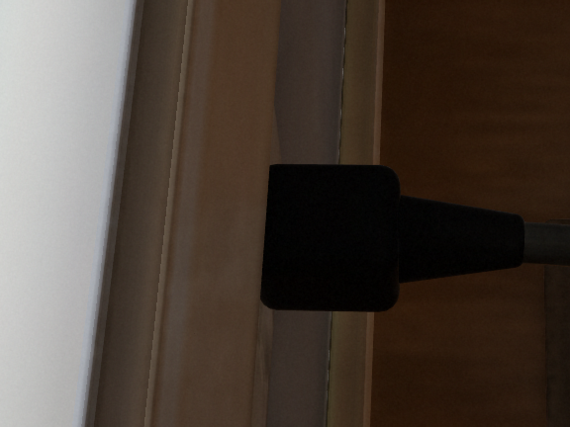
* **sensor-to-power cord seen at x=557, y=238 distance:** 0.34 meters
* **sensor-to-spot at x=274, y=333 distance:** 0.45 meters
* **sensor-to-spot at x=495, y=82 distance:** 0.79 meters
